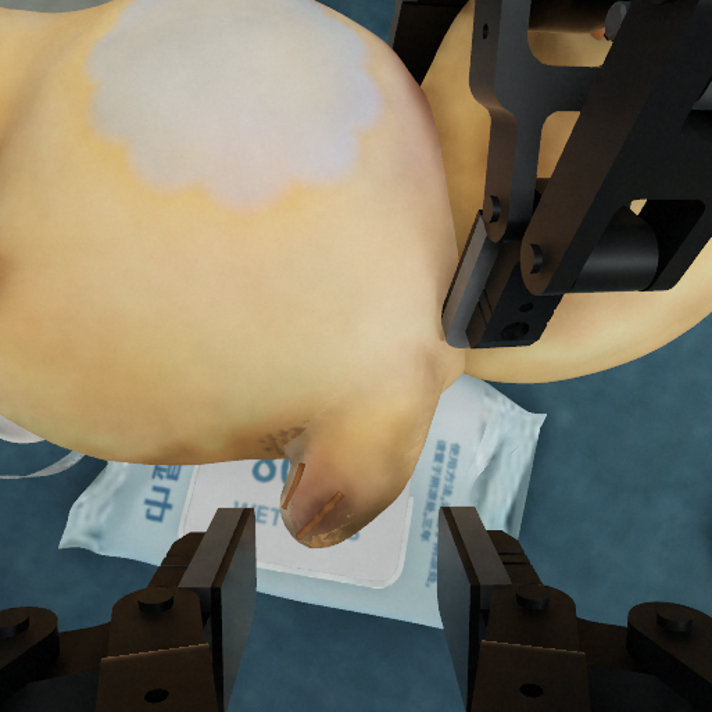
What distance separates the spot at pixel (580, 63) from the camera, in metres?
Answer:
0.163 m.
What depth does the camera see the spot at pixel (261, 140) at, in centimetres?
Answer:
15.5 cm.
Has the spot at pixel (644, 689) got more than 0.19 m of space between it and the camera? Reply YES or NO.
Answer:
NO.
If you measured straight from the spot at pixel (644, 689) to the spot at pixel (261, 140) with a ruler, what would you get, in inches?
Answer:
4.6 in.
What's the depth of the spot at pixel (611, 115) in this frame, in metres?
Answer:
0.103 m.
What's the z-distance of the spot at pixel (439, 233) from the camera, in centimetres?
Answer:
17.3 cm.
